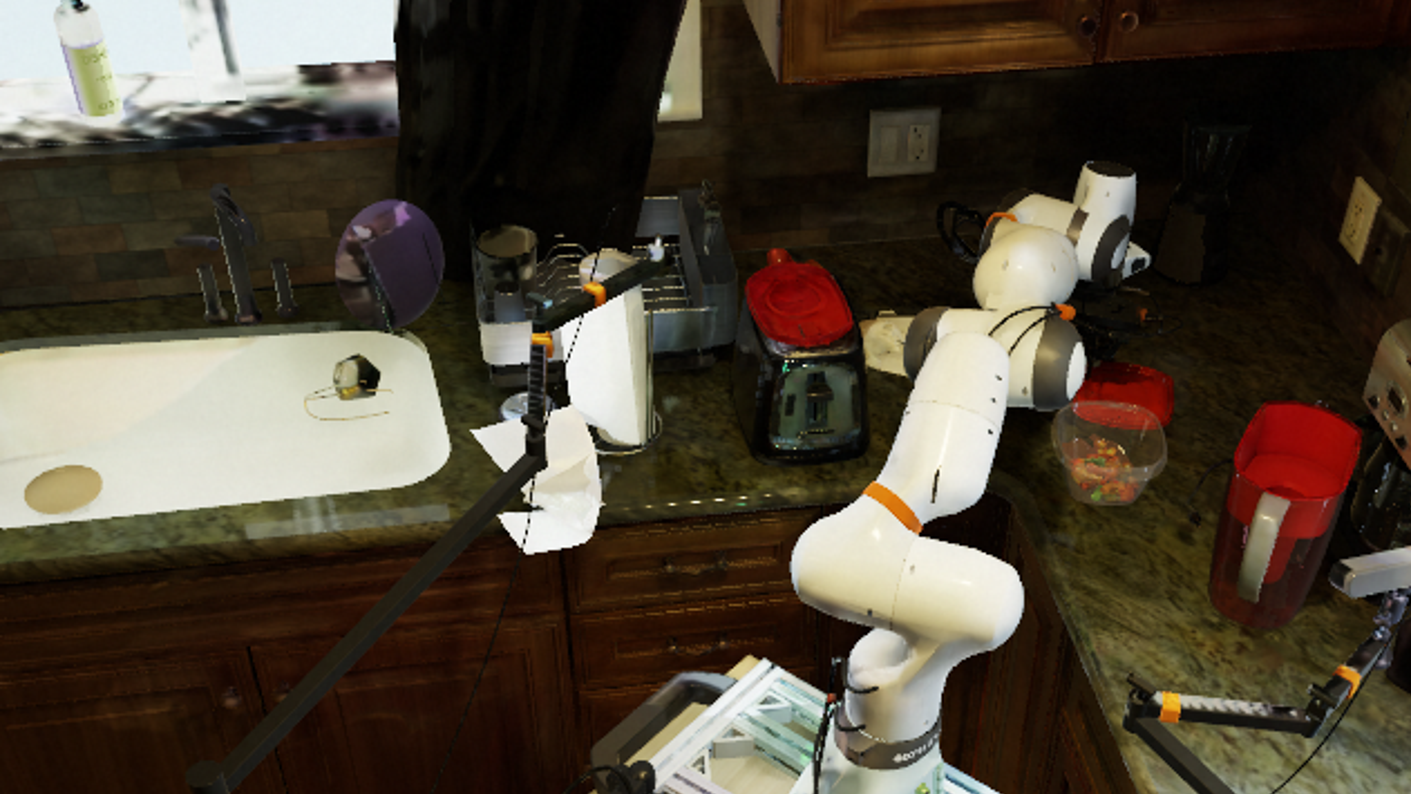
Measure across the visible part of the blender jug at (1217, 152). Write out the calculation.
Real span ~ 14.6 cm
Edge pixels: (1217, 100), (1217, 192)
Span in pixels = 192 - 100 = 92 px
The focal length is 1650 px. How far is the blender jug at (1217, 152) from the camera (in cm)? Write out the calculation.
Depth = focal length * real span / span in pixels = 1650 * 14.6 / 92 = 261.8 cm
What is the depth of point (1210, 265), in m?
2.758
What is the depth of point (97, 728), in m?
2.367
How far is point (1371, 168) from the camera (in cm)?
255.3
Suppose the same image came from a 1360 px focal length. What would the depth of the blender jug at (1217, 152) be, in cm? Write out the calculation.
Depth = focal length * real span / span in pixels = 1360 * 14.6 / 92 = 215.8 cm
